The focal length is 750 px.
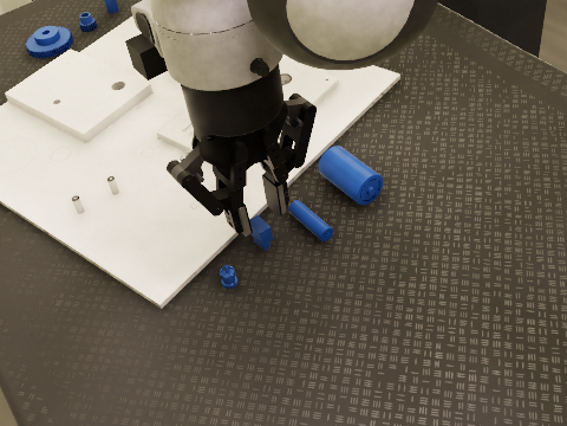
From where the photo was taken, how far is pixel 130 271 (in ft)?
2.234

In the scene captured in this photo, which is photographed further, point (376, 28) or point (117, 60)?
point (117, 60)

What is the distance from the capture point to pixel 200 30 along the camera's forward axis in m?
0.482

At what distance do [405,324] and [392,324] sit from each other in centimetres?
1.0

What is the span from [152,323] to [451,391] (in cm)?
25.4

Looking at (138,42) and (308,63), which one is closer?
(308,63)

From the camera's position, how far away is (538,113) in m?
0.775

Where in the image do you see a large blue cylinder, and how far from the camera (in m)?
[340,176], 0.706 m

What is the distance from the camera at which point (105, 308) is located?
663 mm

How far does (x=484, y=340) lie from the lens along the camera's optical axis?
595mm

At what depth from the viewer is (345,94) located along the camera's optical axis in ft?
2.710

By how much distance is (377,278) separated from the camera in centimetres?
65.0

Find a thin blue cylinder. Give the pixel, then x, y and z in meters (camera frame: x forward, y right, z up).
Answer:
(304, 214), at (0.693, 0.019, -0.002)

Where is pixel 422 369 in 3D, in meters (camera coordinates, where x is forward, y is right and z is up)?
(0.583, 0.107, -0.121)

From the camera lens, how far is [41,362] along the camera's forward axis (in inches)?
24.76

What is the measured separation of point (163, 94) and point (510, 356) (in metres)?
0.493

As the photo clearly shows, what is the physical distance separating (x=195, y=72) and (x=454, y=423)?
31.2 centimetres

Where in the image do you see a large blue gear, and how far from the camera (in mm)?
(58, 43), 970 mm

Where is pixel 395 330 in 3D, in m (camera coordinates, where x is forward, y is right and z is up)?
(0.611, 0.090, -0.095)

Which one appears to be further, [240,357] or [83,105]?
[83,105]
